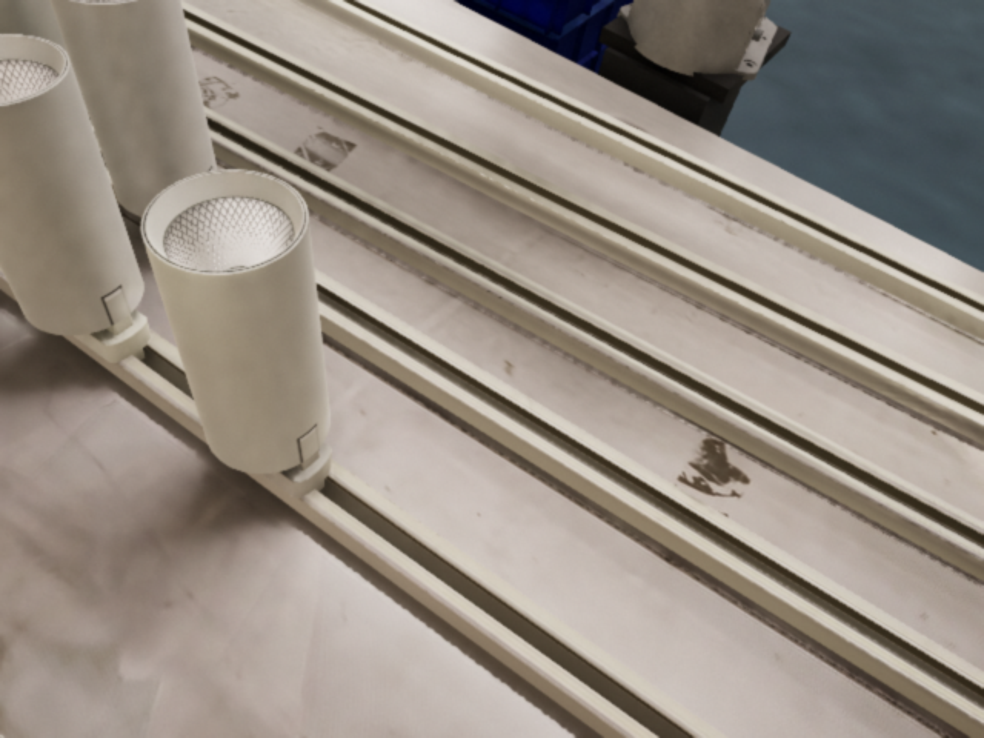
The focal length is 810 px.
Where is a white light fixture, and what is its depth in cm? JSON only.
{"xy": [240, 357], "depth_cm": 39.9}
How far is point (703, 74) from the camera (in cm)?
93.2
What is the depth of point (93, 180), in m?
0.464
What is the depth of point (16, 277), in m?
0.485
